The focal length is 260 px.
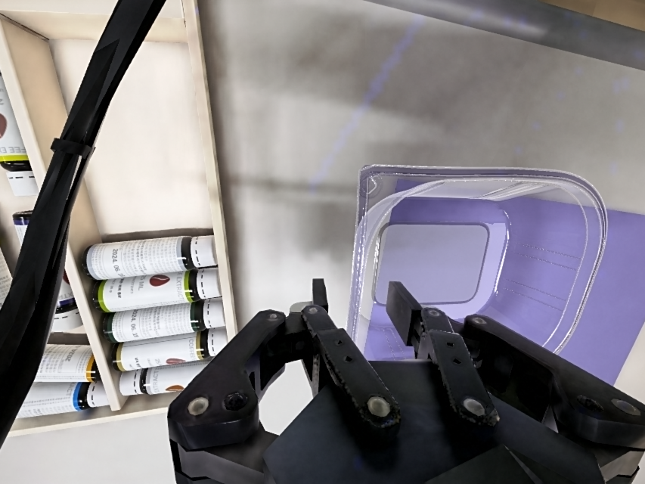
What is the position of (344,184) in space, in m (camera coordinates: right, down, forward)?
(0.016, -0.045, 0.204)

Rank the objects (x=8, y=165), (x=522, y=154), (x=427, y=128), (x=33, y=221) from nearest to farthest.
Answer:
1. (x=33, y=221)
2. (x=8, y=165)
3. (x=427, y=128)
4. (x=522, y=154)

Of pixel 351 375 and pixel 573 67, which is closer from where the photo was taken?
pixel 351 375

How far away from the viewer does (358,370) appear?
81mm

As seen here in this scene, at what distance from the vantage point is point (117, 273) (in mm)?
165

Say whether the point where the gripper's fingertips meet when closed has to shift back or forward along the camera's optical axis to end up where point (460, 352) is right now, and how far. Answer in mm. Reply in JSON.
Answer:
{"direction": "back", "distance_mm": 79}

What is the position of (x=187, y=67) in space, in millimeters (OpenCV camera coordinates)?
(-85, -109, 163)

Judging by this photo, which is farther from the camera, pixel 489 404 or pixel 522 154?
pixel 522 154

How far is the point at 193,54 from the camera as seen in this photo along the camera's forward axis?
141mm

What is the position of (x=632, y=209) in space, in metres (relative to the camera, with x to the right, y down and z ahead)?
(0.299, -0.032, 0.265)

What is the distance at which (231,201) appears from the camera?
7.51 inches

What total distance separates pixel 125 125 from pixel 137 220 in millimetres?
61

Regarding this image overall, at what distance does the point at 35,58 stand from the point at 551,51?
34.2cm

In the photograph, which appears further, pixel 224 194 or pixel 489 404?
pixel 224 194

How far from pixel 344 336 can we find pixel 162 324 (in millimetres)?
144

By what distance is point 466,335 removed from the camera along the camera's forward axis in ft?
0.395

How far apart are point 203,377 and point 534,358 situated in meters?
0.115

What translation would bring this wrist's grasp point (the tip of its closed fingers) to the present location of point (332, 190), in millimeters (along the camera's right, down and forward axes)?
(-13, -73, 31)

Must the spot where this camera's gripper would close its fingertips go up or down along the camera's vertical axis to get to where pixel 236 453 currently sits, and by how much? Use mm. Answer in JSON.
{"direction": "down", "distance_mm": 22}

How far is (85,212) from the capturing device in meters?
0.166

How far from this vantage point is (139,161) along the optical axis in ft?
0.561

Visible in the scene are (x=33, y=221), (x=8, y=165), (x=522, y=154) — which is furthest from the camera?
(x=522, y=154)

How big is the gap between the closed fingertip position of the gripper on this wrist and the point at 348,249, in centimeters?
5.4

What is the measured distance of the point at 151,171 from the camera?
174 millimetres

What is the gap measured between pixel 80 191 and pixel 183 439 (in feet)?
0.571

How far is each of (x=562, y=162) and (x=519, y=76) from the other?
0.280ft

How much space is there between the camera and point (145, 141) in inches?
6.64
